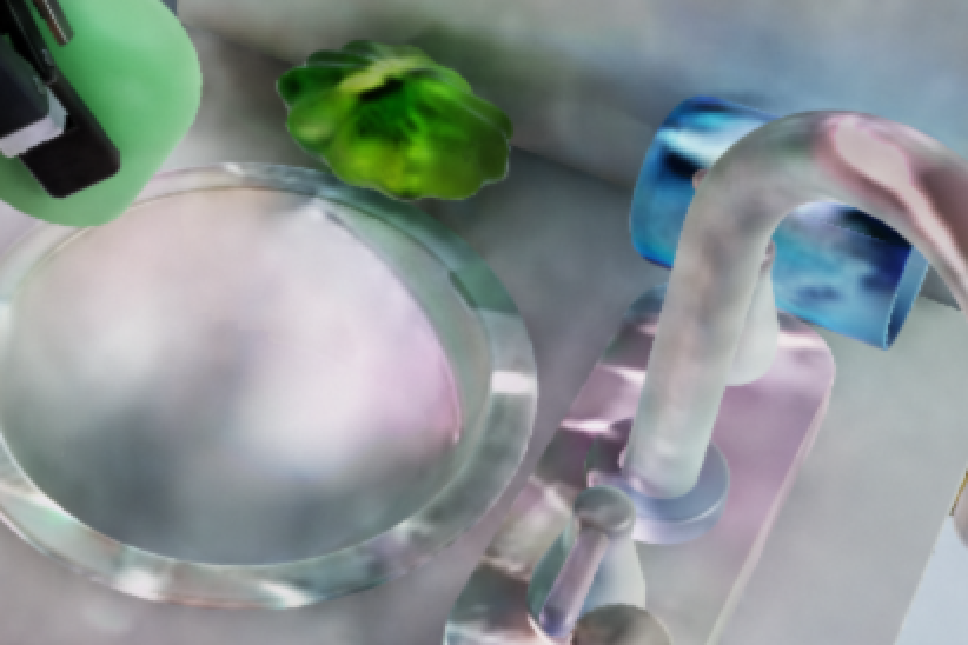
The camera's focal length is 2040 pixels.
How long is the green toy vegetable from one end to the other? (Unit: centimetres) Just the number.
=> 6.9
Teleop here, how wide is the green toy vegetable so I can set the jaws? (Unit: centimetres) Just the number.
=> 4.6
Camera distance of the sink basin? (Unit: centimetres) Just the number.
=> 63.6
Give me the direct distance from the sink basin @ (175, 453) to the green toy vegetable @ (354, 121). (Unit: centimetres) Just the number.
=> 11.8
